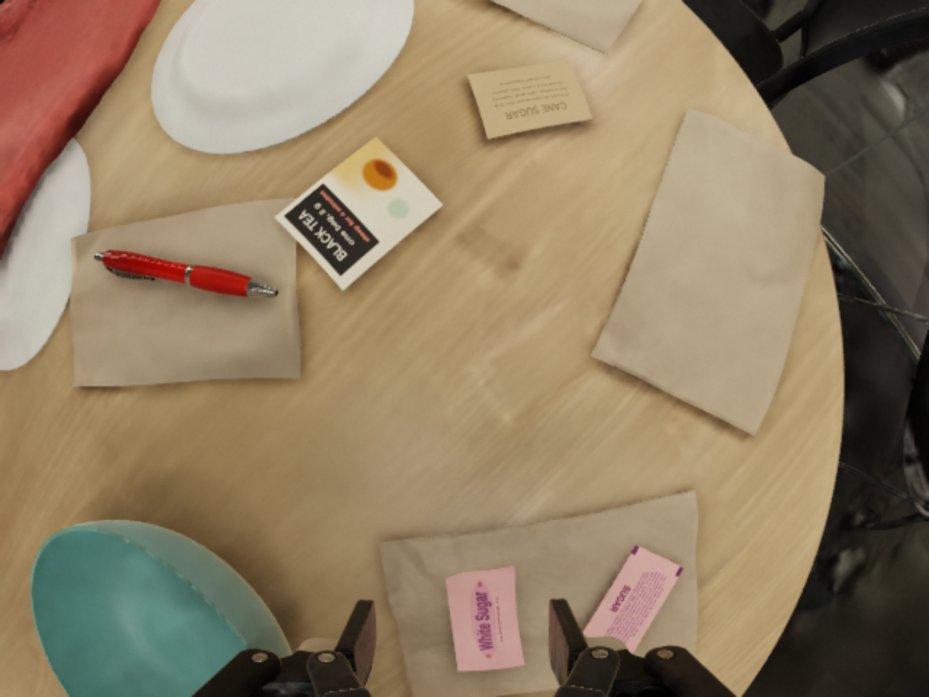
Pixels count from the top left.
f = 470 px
For the TCP to reach the small tan packet at [521, 90], what translation is needed in the TCP frame (millimetres)? Number only. Count right and down and forward as positive.

[32, -249, 52]

For the TCP to reach the brown paper at [723, 318], what translation is needed in the TCP frame (millimetres)? Number only. Count right and down and forward as positive.

[137, -124, 53]

For the TCP to reach pixel [125, 93], what translation is needed in the TCP frame (millimetres)? Number only. Positive means right and down and forward.

[-247, -295, 63]

For the TCP to reach pixel [221, 182], what translation is needed in the TCP frame (millimetres)? Number only. Count right and down and forward as positive.

[-141, -205, 61]

For the TCP to reach pixel [627, 39], what translation is needed in the TCP frame (millimetres)? Number only. Use signs: + is right and down and forward.

[102, -301, 56]

Give the horizontal offset in the image from the fingertips to the pink packet at [626, 593]. Report lengths in millimetres. Number only. Positive means right.

84

Give the along-axis distance from the fingertip plane to the pink packet at [626, 593]. Report lengths in millimetres. Number only.

50

